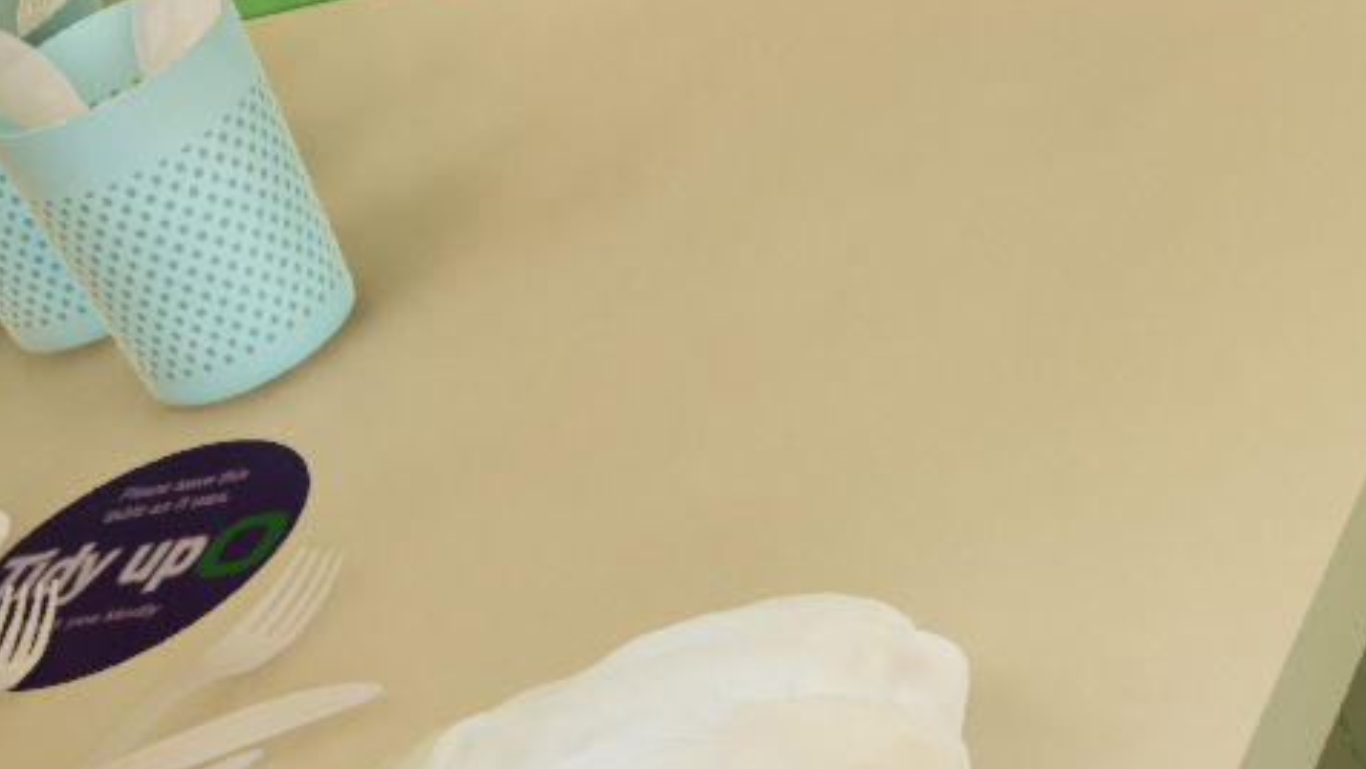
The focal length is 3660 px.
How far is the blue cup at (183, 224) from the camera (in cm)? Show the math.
Actual span ≈ 13.7 cm
Edge pixels: (81, 20), (263, 384)
Span in the image = √((263 − 81)² + (384 − 20)²) = 407 px
Distance from the camera = focal length × actual span / span in the image = 3660 × 13.7 / 407 = 123.2 cm
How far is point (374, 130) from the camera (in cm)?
131.1
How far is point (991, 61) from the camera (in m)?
1.12
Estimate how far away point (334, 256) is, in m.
1.17
